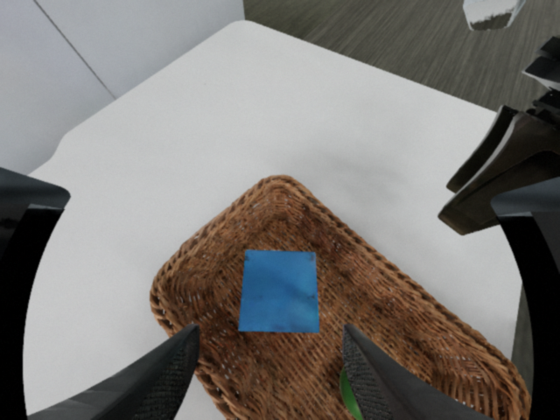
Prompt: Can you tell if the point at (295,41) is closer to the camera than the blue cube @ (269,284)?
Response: no

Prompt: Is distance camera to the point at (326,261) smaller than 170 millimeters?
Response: no

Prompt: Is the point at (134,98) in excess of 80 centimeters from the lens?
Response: no

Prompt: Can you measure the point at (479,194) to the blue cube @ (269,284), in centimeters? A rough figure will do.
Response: Straight line: 15 centimeters.

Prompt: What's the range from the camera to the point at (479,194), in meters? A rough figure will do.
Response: Roughly 0.13 meters.

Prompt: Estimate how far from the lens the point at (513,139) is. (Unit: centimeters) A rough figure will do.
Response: 10 centimeters, roughly.

